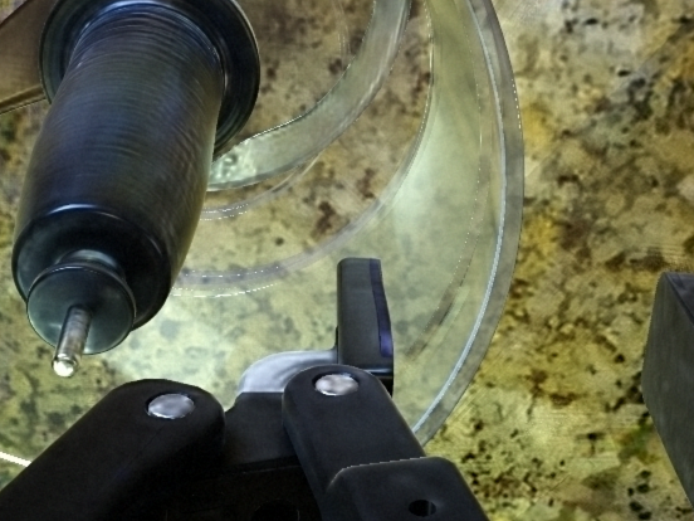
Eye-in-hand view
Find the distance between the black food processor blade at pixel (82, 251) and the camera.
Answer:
9.0 inches
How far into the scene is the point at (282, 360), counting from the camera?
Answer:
5.6 inches
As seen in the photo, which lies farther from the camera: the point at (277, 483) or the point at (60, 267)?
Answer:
the point at (60, 267)
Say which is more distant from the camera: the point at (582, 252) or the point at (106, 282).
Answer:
the point at (582, 252)
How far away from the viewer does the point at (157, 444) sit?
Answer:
4.5 inches
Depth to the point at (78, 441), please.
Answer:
4.4 inches
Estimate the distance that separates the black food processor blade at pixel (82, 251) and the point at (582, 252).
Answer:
8.0 inches
